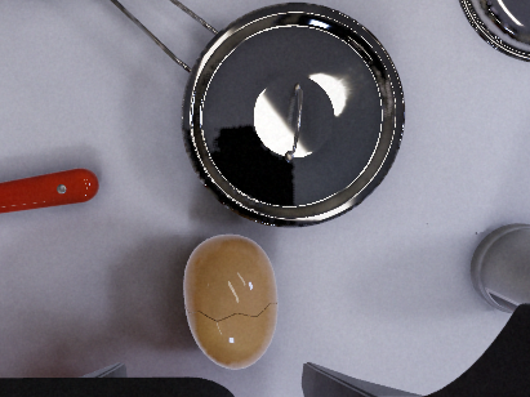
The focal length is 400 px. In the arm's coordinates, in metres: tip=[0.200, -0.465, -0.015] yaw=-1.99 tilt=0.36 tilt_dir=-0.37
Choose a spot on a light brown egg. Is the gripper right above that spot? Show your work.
Light brown egg: at (234, 333)
Spot straight below the gripper: (214, 343)
Offset right in the image ≈ 0.008 m
Offset up in the image ≈ 0.006 m
Image right, in the arm's axes = (cos(yaw), sin(yaw)) = (cos(-1.99), sin(-1.99)) = (-0.407, -0.913)
Image up, in the arm's axes = (-sin(yaw), cos(yaw)) = (0.913, -0.407)
Move = offset right * image right + offset up * image up = 0.008 * (-0.407, -0.913) + 0.006 * (0.913, -0.407) = (0.002, -0.010) m
Goal = tip + move = (0.200, -0.465) + (0.002, -0.010) = (0.202, -0.475) m
Length of the move = sqrt(0.002^2 + (-0.010)^2) = 0.010 m
Lined up (within 0.02 m)? 0.010 < 0.02, so yes
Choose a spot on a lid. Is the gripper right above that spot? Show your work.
Lid: at (277, 80)
Spot straight below the gripper: (214, 343)
Offset right in the image ≈ 0.029 m
Offset up in the image ≈ 0.114 m
Image right, in the arm's axes = (cos(yaw), sin(yaw)) = (cos(-1.99), sin(-1.99)) = (-0.407, -0.913)
Image up, in the arm's axes = (-sin(yaw), cos(yaw)) = (0.913, -0.407)
Move = offset right * image right + offset up * image up = 0.029 * (-0.407, -0.913) + 0.114 * (0.913, -0.407) = (0.092, -0.073) m
Goal = tip + move = (0.200, -0.465) + (0.092, -0.073) = (0.292, -0.538) m
Length of the move = sqrt(0.092^2 + (-0.073)^2) = 0.117 m
Lined up (within 0.02 m)? 0.117 >= 0.02, so no
